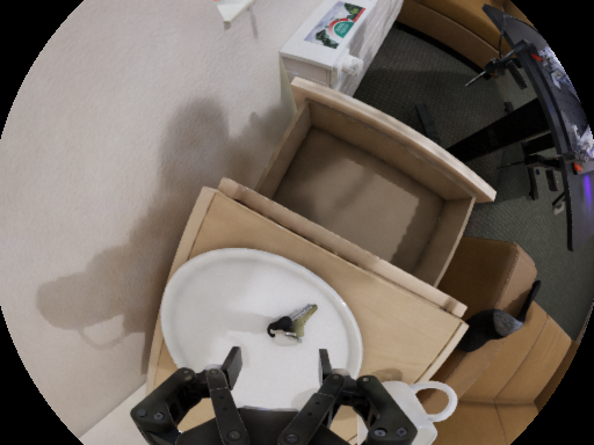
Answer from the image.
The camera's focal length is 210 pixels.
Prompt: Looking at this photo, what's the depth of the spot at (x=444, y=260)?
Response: about 0.287 m

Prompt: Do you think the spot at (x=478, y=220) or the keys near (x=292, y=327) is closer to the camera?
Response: the keys near (x=292, y=327)

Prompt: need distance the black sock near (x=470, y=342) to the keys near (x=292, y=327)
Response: about 0.300 m

